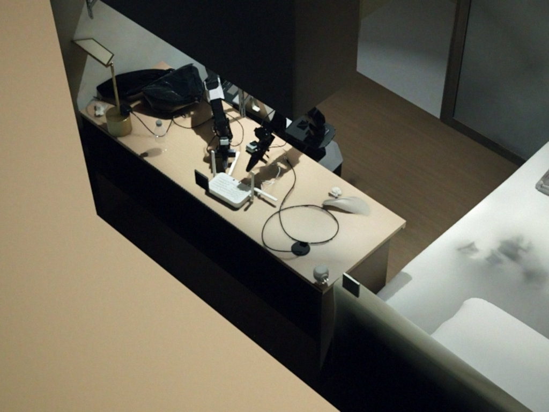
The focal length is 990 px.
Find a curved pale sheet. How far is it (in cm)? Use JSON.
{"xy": [345, 205], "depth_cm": 451.4}
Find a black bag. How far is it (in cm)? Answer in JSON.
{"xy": [170, 88], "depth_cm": 497.3}
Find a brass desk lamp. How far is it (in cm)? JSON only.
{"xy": [118, 123], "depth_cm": 482.5}
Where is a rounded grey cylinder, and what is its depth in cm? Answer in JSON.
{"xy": [320, 271], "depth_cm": 418.0}
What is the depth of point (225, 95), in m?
5.17
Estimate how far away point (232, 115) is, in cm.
499.3
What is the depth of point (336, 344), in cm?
438.7
